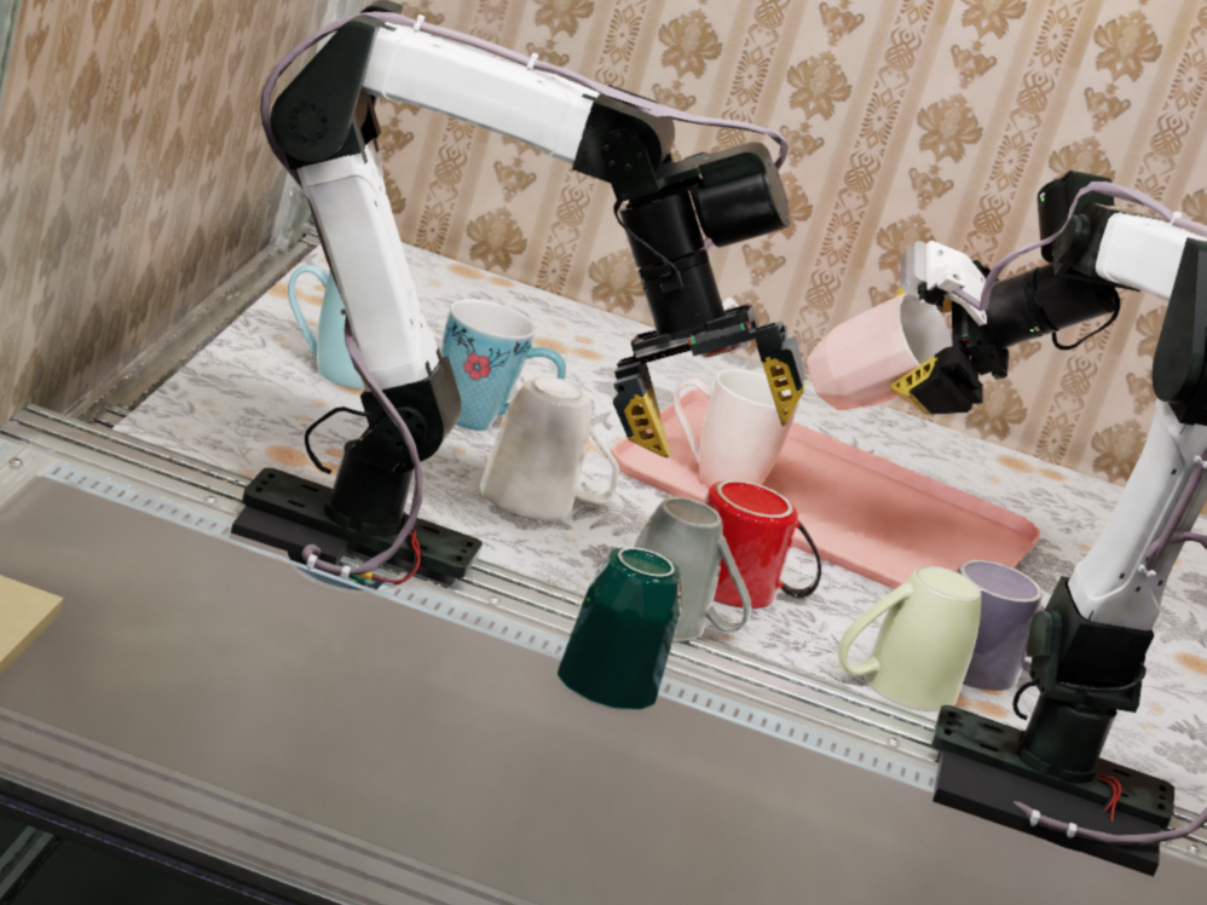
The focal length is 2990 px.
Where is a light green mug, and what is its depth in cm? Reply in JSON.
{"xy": [906, 666], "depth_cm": 250.0}
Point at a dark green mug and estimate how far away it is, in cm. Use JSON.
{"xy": [628, 606], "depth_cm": 233.6}
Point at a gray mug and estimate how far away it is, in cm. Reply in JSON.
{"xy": [677, 534], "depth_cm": 248.1}
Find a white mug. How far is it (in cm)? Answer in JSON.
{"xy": [541, 490], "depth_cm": 265.0}
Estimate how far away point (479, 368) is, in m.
2.762
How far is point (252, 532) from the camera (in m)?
2.475
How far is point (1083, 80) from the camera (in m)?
3.022
